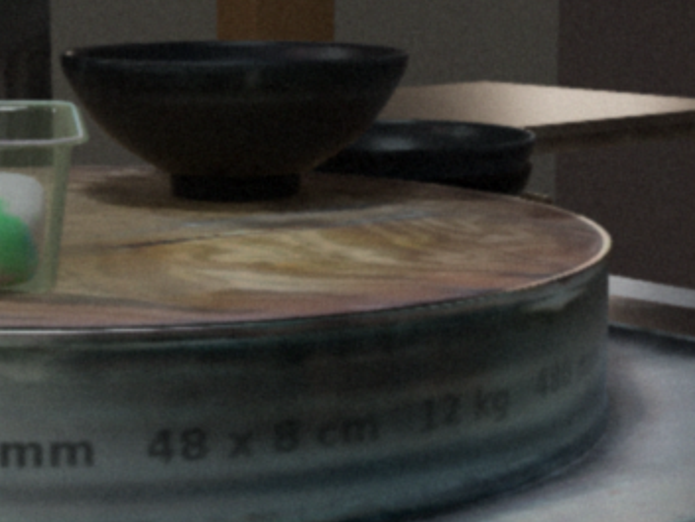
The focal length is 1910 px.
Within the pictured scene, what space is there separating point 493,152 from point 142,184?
0.21 metres

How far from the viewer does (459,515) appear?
71.5cm

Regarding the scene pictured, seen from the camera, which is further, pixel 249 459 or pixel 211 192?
pixel 211 192

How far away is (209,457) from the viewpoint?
668 millimetres

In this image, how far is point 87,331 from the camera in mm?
650

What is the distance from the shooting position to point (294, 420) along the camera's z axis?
2.223 feet

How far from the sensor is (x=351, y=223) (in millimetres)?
898

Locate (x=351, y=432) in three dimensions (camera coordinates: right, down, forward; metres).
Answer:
(0.001, 0.062, 0.689)

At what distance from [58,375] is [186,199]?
32.9 cm

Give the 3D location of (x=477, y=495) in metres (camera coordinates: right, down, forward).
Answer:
(0.049, 0.089, 0.728)

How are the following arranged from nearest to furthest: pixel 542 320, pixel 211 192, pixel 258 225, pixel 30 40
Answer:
pixel 542 320
pixel 258 225
pixel 211 192
pixel 30 40

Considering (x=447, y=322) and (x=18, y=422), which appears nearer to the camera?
(x=18, y=422)

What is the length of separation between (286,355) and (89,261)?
0.15 meters

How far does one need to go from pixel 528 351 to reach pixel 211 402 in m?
0.14

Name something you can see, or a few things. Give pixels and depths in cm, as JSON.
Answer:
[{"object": "black bowl", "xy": [260, 150], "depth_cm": 92.5}]

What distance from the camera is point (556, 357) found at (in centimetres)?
76.6

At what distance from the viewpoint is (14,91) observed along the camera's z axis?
47.80 inches

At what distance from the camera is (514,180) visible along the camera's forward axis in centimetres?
113.0
